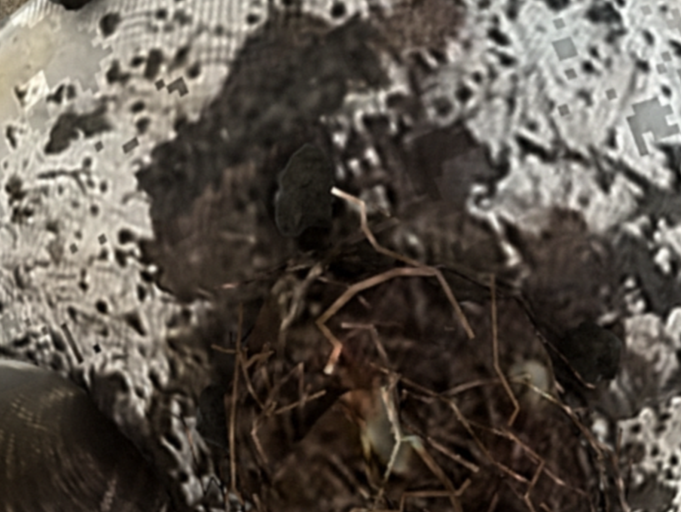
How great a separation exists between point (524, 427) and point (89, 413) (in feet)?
0.489

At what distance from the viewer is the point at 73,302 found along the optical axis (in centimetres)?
19.2

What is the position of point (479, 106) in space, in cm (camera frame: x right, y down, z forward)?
(4.0, -4.6, 16.1)

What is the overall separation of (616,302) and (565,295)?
0.055 ft

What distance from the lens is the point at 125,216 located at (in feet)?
0.604

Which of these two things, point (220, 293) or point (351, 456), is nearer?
point (351, 456)

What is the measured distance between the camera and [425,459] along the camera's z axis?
130 mm

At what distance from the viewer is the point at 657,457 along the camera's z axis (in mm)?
162

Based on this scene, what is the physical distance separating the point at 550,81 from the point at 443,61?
0.033 meters

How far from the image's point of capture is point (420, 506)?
0.133 m

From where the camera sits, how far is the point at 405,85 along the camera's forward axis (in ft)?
0.536

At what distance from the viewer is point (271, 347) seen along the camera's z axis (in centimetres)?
15.1

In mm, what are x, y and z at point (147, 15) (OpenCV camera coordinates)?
(-67, -85, 175)

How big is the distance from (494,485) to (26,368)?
174mm

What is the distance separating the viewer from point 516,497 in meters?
0.133

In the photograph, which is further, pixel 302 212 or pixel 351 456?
pixel 302 212

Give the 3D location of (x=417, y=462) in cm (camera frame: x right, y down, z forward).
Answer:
(1.9, 5.2, 13.3)

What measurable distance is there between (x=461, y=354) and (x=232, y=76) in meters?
0.110

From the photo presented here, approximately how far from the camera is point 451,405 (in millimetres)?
132

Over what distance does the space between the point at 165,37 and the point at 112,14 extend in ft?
0.081

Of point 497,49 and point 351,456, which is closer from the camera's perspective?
point 351,456
